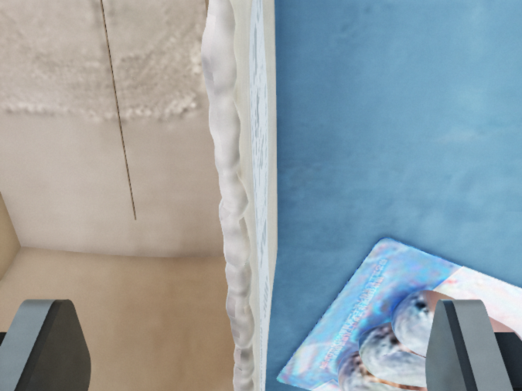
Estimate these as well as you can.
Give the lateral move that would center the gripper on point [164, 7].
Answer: Left 4.1 cm
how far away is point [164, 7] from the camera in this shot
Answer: 23.1 cm
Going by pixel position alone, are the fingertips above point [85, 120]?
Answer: No
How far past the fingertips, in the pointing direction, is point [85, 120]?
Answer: 15.6 cm
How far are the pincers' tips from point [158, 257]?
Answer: 20.7 cm
